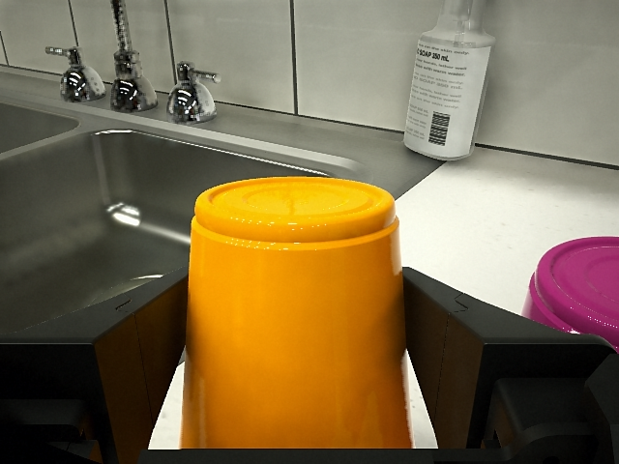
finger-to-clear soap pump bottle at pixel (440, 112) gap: 41cm
